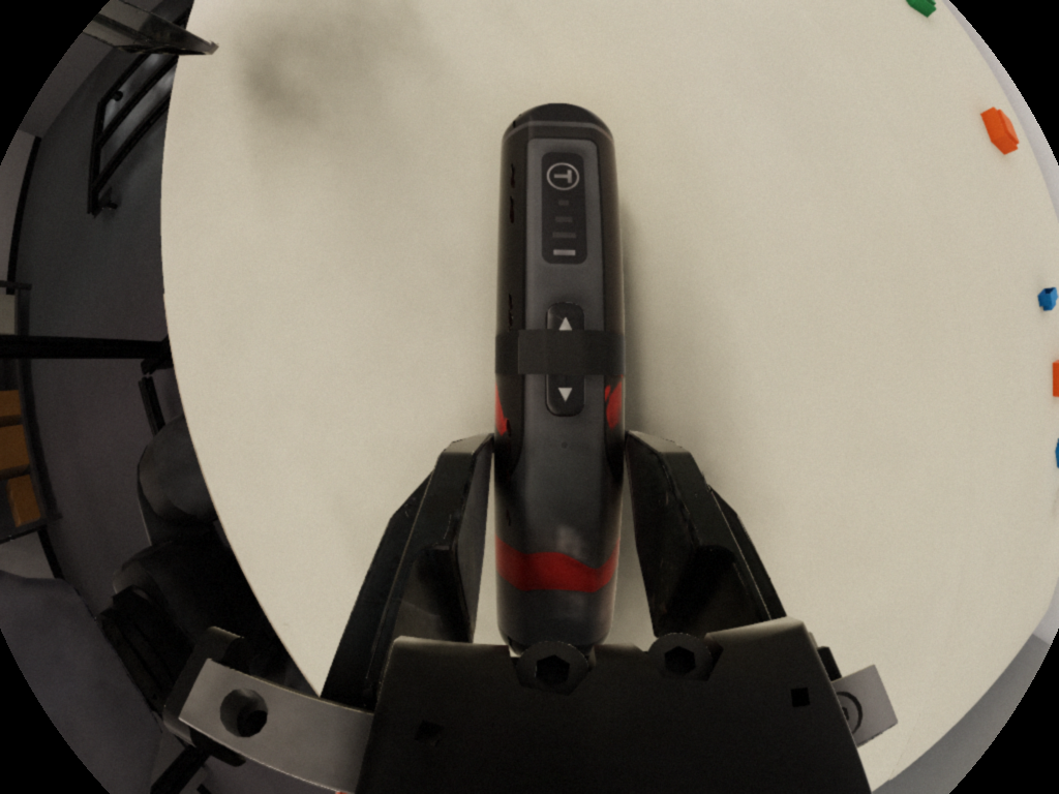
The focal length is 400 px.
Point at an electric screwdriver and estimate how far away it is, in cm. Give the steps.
Location: (538, 437)
Edges: (495, 379), (624, 379)
Size in the image = 624 − 495 = 129 px
Actual size ≈ 3.1 cm
Distance from the camera = focal length × actual size ÷ size in the image = 400 × 3.1 ÷ 129 = 9.6 cm
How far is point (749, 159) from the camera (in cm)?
12.7
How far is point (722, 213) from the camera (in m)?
0.129
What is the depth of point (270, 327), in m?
0.135
